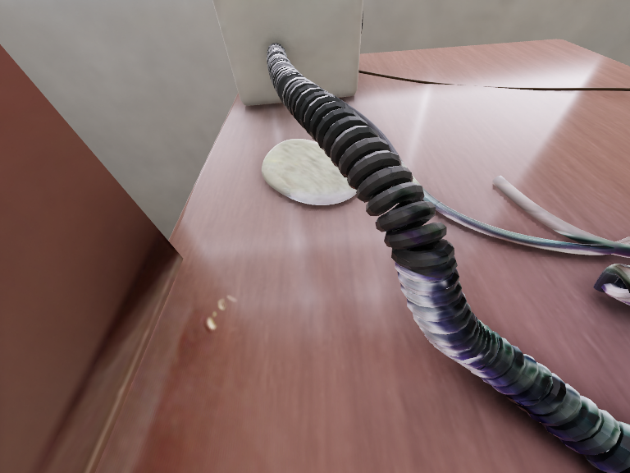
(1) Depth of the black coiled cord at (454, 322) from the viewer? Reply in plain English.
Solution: 5.9 centimeters or so.
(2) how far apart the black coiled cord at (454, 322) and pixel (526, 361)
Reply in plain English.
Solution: About 3.2 centimeters apart.
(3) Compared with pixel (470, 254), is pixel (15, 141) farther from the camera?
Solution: nope
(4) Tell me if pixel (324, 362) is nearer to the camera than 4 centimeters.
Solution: nope
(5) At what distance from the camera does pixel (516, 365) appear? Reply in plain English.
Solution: I'd estimate 6.8 centimeters.
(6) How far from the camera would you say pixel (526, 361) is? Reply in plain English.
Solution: Depth: 7.0 centimeters.
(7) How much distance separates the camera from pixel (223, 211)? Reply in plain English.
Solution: About 13.9 centimeters.
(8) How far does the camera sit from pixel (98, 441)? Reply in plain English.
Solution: About 7.3 centimeters from the camera.
